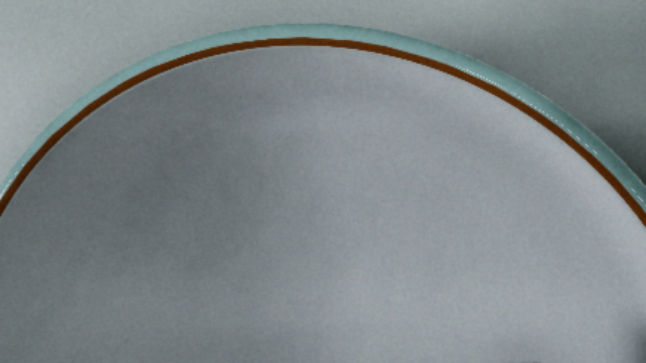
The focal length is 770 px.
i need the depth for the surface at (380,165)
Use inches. ~5.6 in
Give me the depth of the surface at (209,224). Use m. ~0.154 m
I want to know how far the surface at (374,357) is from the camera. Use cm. ~15.5 cm
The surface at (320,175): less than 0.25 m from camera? Yep
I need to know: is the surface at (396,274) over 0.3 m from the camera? Nope
